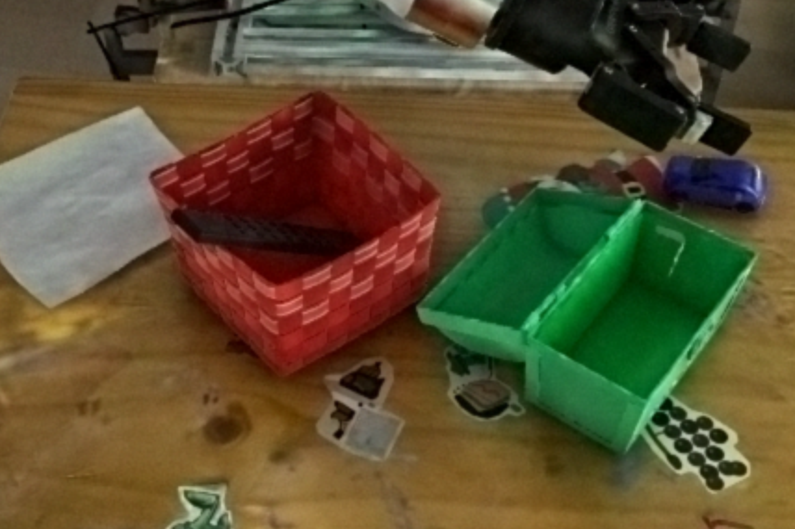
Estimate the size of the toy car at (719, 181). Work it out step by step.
Physical size ≈ 6.9 cm
Opposite edges: (663, 172), (766, 190)
Size in the image = √((766 − 663)² + (190 − 172)²) = 105 px
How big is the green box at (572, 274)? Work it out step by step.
Physical size ≈ 15.3 cm
Opposite edges: (499, 221), (692, 363)
Size in the image = √((692 − 499)² + (363 − 221)²) = 240 px
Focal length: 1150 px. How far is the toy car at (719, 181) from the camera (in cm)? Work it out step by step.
Depth = focal length × physical size ÷ size in the image = 1150 × 6.9 ÷ 105 = 75.6 cm
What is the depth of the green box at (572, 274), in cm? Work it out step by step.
Depth = focal length × physical size ÷ size in the image = 1150 × 15.3 ÷ 240 = 73.3 cm
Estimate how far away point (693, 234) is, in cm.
69.0
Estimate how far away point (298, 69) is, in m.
1.282
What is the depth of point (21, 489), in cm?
64.2
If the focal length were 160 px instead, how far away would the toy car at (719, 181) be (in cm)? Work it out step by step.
Depth = focal length × physical size ÷ size in the image = 160 × 6.9 ÷ 105 = 10.5 cm
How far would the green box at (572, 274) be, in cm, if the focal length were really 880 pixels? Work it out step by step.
Depth = focal length × physical size ÷ size in the image = 880 × 15.3 ÷ 240 = 56.1 cm
